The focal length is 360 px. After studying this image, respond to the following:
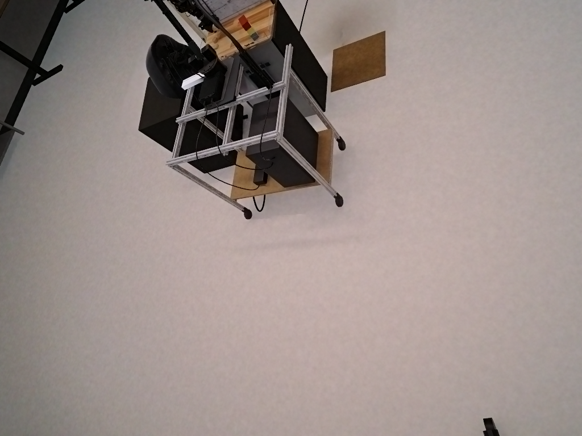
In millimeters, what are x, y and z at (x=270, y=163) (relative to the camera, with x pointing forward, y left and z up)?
(1445, 83, 220)

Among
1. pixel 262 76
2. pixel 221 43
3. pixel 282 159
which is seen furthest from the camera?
pixel 221 43

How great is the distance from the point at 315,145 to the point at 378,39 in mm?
781

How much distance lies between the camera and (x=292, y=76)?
1364mm

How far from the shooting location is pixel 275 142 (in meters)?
1.352

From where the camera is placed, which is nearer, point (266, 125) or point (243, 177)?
point (266, 125)

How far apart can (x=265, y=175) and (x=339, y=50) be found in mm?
897

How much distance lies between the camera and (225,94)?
1.408 m

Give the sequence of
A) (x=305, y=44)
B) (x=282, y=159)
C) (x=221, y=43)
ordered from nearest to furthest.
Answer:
(x=282, y=159), (x=221, y=43), (x=305, y=44)

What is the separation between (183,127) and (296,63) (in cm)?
60.8

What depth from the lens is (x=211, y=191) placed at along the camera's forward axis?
1686mm

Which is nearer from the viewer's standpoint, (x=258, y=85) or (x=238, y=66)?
(x=238, y=66)

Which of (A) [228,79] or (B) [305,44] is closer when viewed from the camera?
(A) [228,79]

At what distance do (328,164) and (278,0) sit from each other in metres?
0.762

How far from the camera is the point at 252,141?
125.5cm

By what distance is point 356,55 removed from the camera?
1.950m

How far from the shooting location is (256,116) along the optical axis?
1462mm

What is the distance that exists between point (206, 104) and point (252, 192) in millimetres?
477

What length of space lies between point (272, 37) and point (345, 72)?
1.871 ft

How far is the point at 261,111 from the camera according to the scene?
4.786 ft

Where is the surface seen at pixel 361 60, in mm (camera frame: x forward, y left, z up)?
(1919, -376, 839)

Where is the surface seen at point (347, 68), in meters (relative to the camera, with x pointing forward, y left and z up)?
(1.951, -0.306, 0.810)

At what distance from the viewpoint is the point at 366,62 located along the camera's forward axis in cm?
189.7
